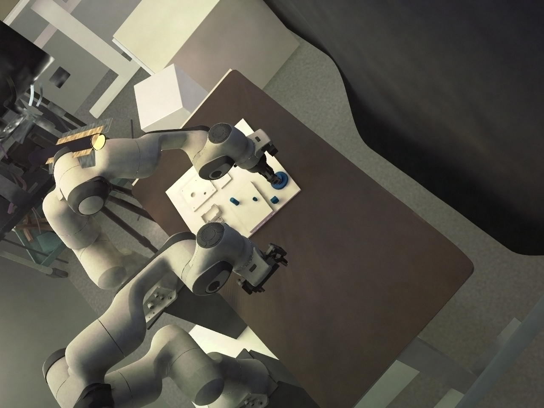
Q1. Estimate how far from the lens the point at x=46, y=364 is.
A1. 178 centimeters

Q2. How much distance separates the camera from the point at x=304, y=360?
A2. 222 centimeters

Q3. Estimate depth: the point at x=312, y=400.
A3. 247 centimeters

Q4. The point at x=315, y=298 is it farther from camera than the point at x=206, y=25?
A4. no

